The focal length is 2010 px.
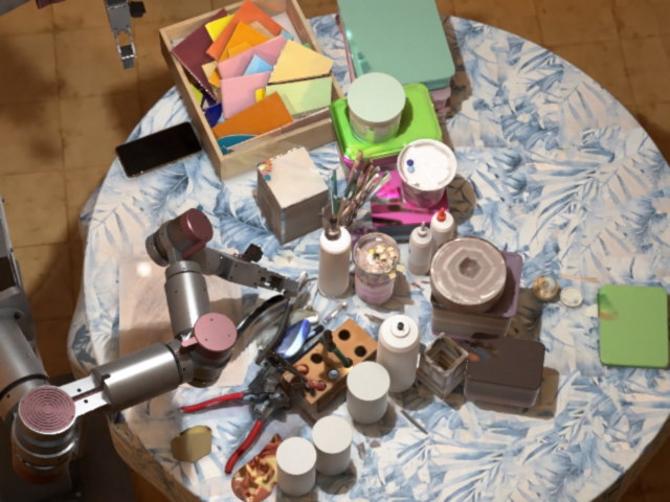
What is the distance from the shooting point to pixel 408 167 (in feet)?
12.474

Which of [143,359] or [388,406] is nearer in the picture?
[143,359]

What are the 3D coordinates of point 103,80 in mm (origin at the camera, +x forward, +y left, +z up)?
(5004, 576, 425)

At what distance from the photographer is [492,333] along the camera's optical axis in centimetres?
379.4

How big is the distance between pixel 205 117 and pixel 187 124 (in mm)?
39

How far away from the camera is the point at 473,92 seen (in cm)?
410.9

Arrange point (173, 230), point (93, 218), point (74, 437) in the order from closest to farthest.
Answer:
point (74, 437) → point (173, 230) → point (93, 218)

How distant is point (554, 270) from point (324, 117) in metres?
0.542

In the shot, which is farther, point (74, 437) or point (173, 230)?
point (173, 230)

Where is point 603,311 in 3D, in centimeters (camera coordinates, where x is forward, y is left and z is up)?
(386.8, -51.6, -11.6)

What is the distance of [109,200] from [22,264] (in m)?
0.849

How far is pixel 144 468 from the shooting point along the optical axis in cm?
380.8

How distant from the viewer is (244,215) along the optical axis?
13.012ft

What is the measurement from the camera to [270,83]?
398.4 cm

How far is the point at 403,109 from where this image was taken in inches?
152.86

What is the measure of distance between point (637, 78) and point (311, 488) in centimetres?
177.8

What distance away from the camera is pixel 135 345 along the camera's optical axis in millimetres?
3825
